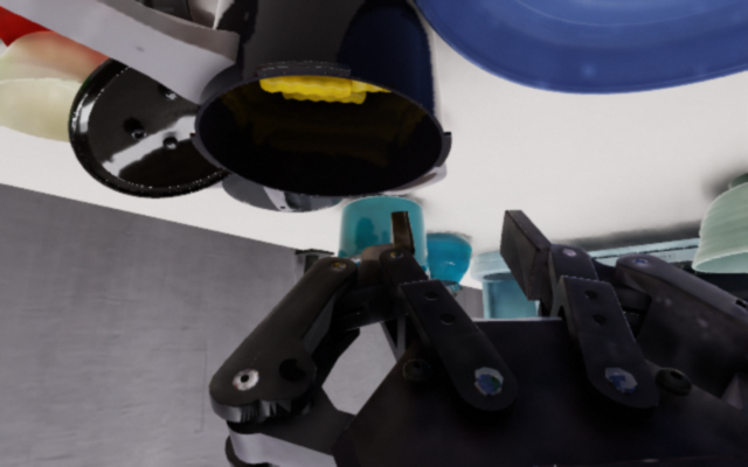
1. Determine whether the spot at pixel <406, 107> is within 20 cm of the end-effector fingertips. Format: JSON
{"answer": true}
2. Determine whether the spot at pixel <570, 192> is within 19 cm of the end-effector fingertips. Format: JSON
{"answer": false}
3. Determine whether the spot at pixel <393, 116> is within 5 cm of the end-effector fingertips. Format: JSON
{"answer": false}
